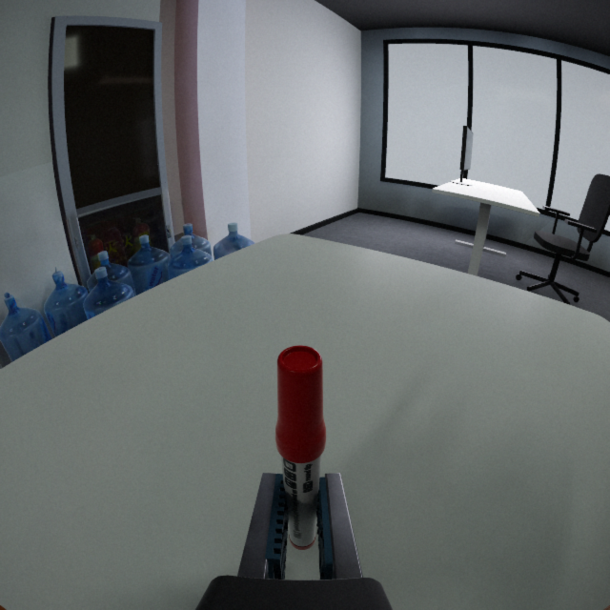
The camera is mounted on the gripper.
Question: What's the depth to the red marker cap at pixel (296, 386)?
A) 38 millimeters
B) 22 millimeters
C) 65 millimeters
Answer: C

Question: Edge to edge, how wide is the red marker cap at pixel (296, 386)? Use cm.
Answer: 1.1 centimeters

